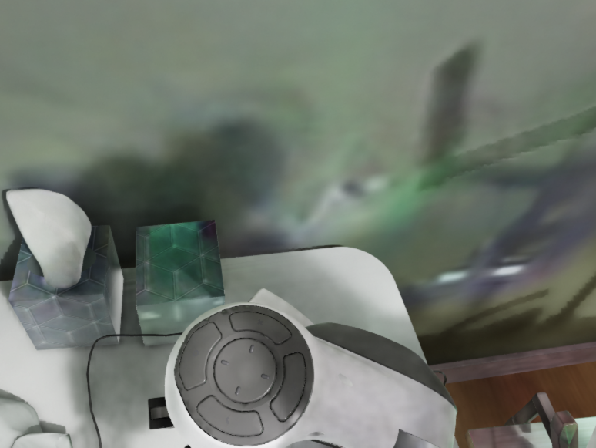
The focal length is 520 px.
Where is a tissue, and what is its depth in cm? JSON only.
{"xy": [60, 234], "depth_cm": 61.2}
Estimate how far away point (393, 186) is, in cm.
80.9
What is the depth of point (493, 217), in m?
0.918
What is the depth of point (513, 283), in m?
1.116
